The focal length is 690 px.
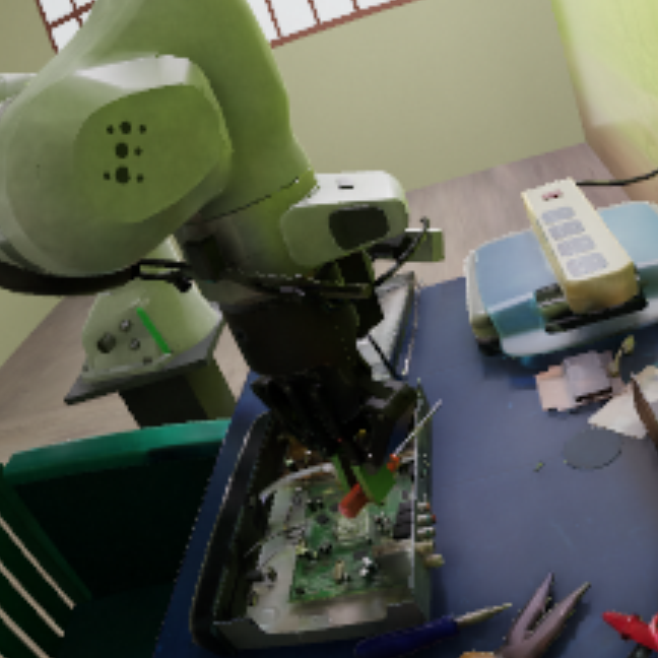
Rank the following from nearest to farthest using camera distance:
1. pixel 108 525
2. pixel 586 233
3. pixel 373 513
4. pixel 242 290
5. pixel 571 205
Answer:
1. pixel 242 290
2. pixel 373 513
3. pixel 586 233
4. pixel 571 205
5. pixel 108 525

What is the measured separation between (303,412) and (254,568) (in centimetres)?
17.7

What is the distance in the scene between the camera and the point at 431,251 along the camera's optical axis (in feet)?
1.445

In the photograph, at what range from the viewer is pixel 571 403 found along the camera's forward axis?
0.566 meters

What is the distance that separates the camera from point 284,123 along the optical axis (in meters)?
0.352

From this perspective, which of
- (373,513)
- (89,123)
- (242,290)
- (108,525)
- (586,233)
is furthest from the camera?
(108,525)

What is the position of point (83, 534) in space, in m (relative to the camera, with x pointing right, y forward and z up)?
(-0.363, 0.942, -0.302)

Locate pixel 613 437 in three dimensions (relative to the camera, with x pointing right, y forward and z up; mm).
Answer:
(225, 514, -90)

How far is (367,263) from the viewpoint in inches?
16.82

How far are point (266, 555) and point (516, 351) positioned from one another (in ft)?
0.962

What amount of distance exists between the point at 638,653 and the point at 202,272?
318 millimetres

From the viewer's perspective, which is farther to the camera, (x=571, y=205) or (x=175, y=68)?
(x=571, y=205)

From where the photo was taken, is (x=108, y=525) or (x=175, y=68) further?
(x=108, y=525)

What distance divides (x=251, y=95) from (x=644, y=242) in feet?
1.621

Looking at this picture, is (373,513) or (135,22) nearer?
(135,22)

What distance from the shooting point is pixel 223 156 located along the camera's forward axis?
0.310 metres

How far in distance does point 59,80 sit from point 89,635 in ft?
2.949

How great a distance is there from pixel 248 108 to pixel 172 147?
0.058 meters

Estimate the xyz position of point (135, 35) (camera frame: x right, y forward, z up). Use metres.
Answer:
(-0.093, 0.289, 0.132)

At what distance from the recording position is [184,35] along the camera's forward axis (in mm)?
300

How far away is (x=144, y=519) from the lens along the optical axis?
36.39 inches

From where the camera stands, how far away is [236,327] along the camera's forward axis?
39.1cm

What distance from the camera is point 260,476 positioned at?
1.968 feet
